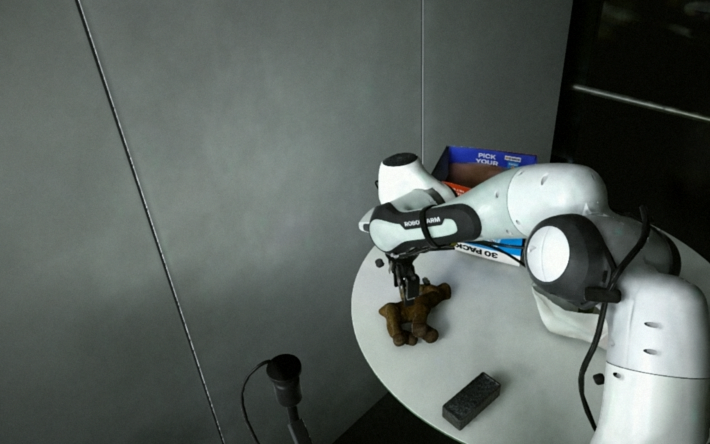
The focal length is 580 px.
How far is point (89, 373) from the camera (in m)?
1.38
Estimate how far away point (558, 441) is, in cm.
109.3
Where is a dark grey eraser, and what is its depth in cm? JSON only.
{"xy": [461, 413], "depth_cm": 112.0}
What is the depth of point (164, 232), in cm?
138.1
